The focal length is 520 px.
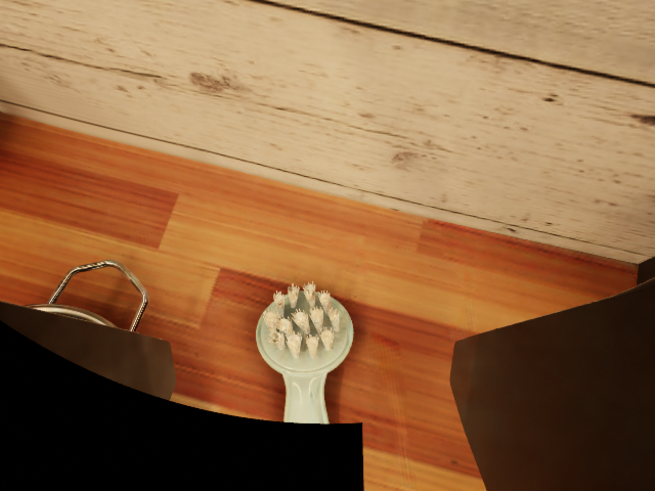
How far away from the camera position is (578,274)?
24.1 cm

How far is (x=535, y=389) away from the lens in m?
0.073

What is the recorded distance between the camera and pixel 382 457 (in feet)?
0.713

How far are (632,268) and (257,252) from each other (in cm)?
17.4

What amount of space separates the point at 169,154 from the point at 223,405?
12.3 centimetres

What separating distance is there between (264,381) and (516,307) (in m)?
0.117

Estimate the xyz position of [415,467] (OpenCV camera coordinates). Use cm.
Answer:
(3.6, 9.2, 21.6)

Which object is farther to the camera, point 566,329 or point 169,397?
point 169,397

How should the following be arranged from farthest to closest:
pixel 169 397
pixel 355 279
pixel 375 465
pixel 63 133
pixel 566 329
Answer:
1. pixel 63 133
2. pixel 355 279
3. pixel 375 465
4. pixel 169 397
5. pixel 566 329

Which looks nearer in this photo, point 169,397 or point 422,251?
point 169,397

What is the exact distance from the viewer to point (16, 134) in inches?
10.26

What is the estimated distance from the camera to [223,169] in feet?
0.839

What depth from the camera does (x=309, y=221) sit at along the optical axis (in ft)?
0.814

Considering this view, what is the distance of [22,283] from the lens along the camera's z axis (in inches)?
9.38

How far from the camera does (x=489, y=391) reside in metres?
0.091

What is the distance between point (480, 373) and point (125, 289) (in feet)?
0.609

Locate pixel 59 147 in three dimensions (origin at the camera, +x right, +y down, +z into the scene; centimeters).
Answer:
(-13.2, -4.8, 25.9)

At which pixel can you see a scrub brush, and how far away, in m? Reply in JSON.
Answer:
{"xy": [312, 328], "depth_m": 0.219}

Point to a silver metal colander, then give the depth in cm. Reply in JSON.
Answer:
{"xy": [57, 292], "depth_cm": 20.8}
